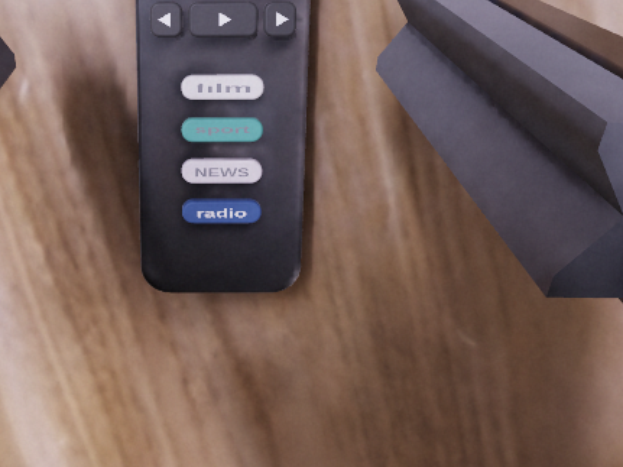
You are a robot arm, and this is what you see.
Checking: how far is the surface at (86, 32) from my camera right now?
13.2 centimeters or so.
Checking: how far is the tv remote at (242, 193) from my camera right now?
13.7 centimeters or so.
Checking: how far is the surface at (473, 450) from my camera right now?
19.9 centimeters or so.
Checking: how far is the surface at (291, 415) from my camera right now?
18.4 centimeters or so.
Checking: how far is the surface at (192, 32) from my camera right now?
11.9 centimeters or so.
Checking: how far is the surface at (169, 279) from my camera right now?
14.2 centimeters or so.
